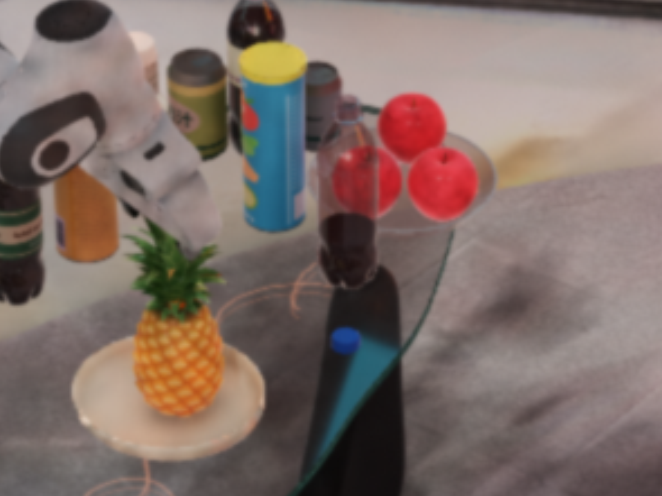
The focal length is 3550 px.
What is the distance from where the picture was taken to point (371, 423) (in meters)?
3.872

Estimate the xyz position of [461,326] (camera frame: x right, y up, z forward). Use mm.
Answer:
(160, -96, 4357)

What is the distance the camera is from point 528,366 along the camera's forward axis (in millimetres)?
4289

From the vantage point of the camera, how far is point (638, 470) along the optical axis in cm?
412.4

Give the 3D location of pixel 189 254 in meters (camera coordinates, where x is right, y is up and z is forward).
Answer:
(-0.136, -0.006, 3.409)

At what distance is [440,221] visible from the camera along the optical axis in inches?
150.97

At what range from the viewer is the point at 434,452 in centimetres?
415.1

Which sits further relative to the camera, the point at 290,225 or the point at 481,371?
the point at 481,371

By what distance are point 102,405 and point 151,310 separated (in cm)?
12.6

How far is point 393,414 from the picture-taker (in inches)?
154.01

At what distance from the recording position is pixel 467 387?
167.53 inches

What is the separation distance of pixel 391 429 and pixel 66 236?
1.428 ft

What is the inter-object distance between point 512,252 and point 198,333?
3.457 feet

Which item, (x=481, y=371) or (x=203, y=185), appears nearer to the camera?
(x=203, y=185)

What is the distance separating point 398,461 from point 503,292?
1.654ft

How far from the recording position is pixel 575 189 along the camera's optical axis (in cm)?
460.6

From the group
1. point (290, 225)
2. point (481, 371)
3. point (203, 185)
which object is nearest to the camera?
point (203, 185)
